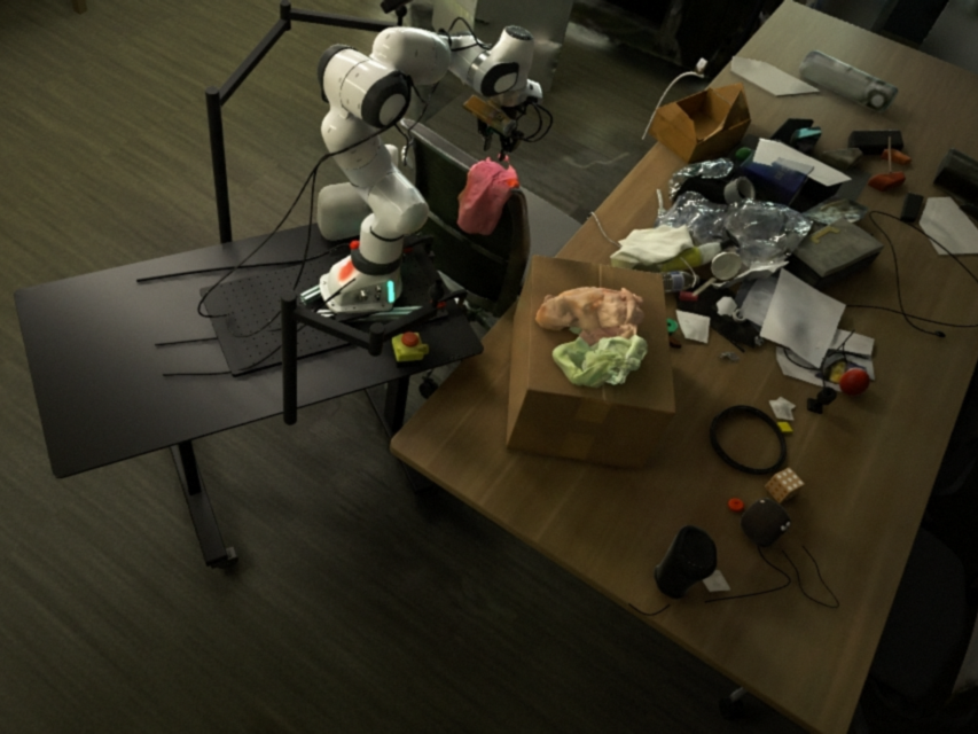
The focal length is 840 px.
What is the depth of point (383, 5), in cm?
215.0
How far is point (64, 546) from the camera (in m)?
2.626
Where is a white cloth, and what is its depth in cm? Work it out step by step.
Pixel: (650, 251)
Opposite edges: (610, 257), (692, 243)
Span in the image = sqrt((692 - 610)^2 + (257 - 243)^2) = 83 px
Actual span: about 24.8 cm
Depth = focal length * actual span / span in the image = 840 * 24.8 / 83 = 251.0 cm
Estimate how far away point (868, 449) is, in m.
2.268
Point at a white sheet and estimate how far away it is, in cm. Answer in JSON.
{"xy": [815, 314], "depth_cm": 252.0}
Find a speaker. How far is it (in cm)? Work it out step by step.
Pixel: (690, 545)
Opposite edges: (667, 596), (708, 533)
Span in the image = sqrt((708 - 667)^2 + (596 - 533)^2) = 75 px
Actual span: about 18.0 cm
Depth = focal length * actual span / span in the image = 840 * 18.0 / 75 = 201.6 cm
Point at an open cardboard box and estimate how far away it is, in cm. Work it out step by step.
Pixel: (687, 125)
Opposite edges: (659, 141), (747, 106)
Span in the image = sqrt((747 - 659)^2 + (141 - 106)^2) = 95 px
Actual span: about 33.2 cm
Depth = focal length * actual span / span in the image = 840 * 33.2 / 95 = 293.6 cm
